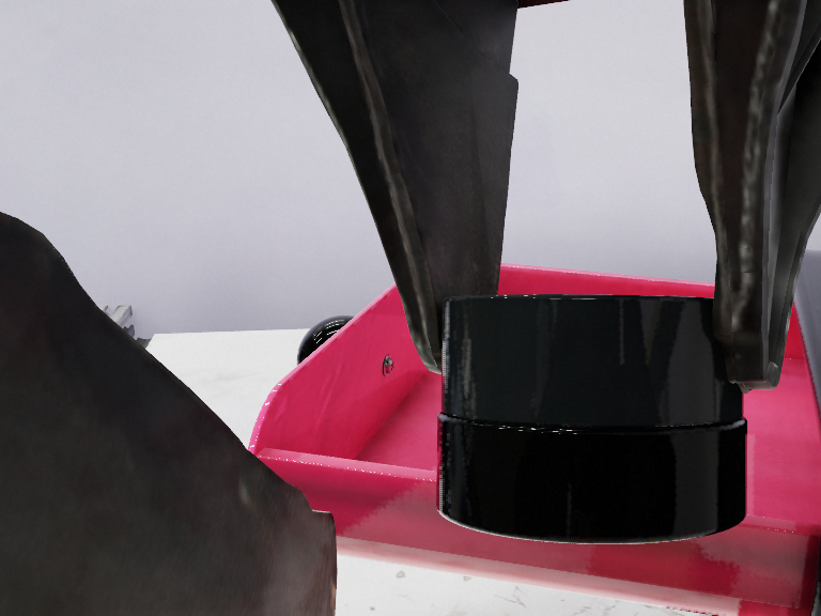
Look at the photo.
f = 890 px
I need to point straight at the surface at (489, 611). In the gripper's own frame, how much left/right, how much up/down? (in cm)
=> Move 3.5 cm left and 20.7 cm down.
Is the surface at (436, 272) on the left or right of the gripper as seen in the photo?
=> Easy: left.
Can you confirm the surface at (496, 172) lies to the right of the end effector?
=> No.
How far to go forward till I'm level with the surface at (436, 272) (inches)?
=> That'd be 1.9 in.
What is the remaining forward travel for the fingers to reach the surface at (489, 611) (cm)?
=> The surface at (489, 611) is 27.4 cm ahead.
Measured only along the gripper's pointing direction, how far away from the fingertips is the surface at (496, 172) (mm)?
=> 73 mm more.
